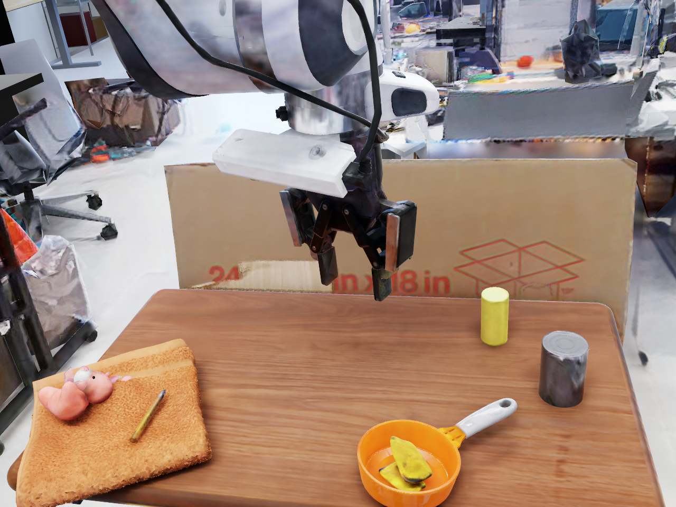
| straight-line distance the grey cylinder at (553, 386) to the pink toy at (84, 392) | 46.5 cm |
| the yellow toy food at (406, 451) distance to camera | 57.7 cm |
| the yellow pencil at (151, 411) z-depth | 65.3 cm |
